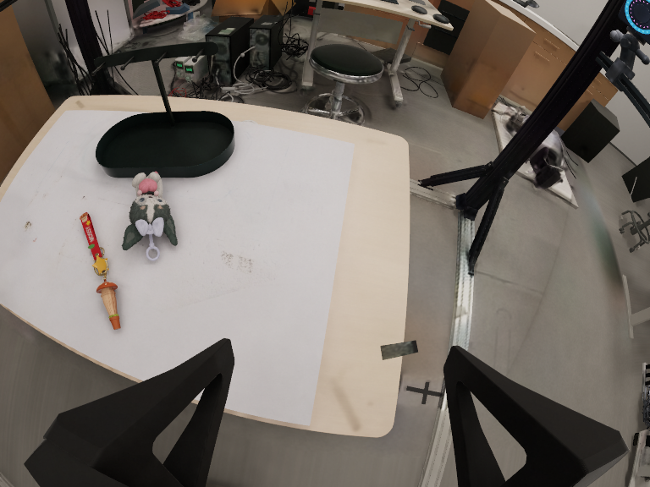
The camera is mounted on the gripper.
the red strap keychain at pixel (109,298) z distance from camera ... 33.1 centimetres
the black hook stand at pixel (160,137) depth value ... 49.8 centimetres
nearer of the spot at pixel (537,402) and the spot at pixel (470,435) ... the spot at pixel (537,402)
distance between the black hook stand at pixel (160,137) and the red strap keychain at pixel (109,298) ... 33.8 centimetres
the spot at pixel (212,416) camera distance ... 8.9 centimetres
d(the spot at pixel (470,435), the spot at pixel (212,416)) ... 9.4 centimetres
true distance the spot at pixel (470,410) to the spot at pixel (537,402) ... 3.7 centimetres
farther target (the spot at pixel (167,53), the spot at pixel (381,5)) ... the spot at pixel (381,5)
